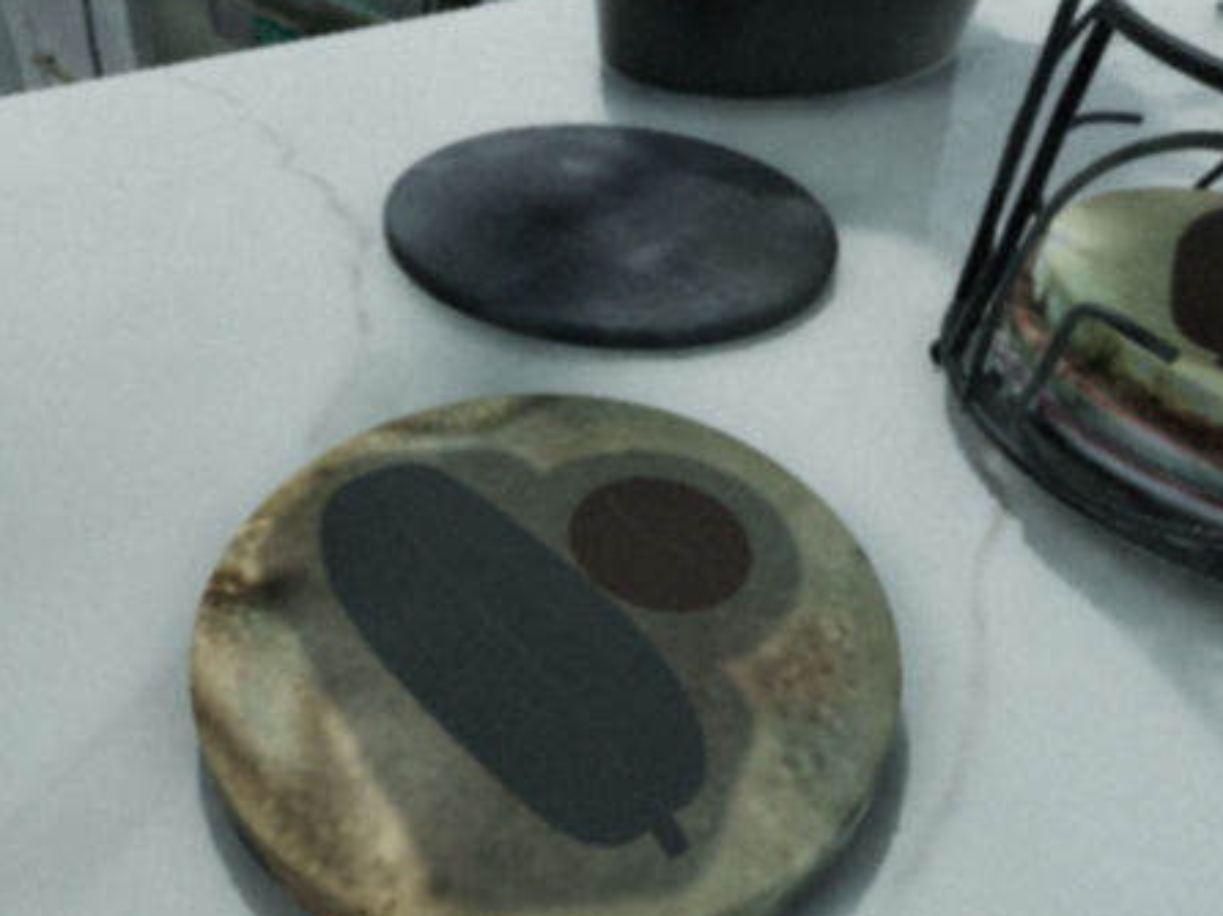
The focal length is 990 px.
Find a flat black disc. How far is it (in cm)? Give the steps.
Position in the image: (623, 278)
Endpoints: (384, 237), (839, 237)
Size in the image = 839 − 384 = 455 px
Physical size ≈ 10.9 cm
Distance from the camera = focal length × physical size / size in the image = 990 × 10.9 / 455 = 23.7 cm
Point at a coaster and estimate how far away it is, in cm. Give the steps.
Position in the image: (514, 618)
Endpoints: (189, 691), (901, 691)
Size in the image = 901 − 189 = 712 px
Physical size ≈ 9.0 cm
Distance from the camera = focal length × physical size / size in the image = 990 × 9.0 / 712 = 12.5 cm
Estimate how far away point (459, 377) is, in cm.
19.3
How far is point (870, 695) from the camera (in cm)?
12.9
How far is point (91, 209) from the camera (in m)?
0.234
